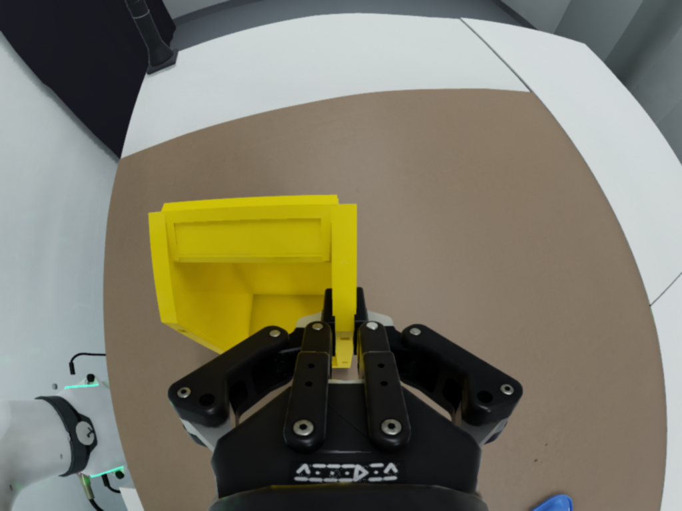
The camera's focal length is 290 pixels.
Input: Guess how far point (x=657, y=279) is from the lens. Reply in plain English.
Output: It's 0.305 metres away.
Input: How far is point (x=657, y=279) from point (x=204, y=211)? Reply in plain English.
Output: I'd say 0.662 metres.
Input: I want the depth gap: how far behind point (x=356, y=308) is point (x=588, y=383)? Reply in plain English.
Output: 0.116 metres farther.
Input: Is point (x=195, y=83) nearer than 0.9 metres to the camera or not? (yes/no)
Output: Yes
Input: Could you estimate how far point (x=665, y=293) is from the camera? Reply in plain English.
Output: Estimated at 0.295 metres.
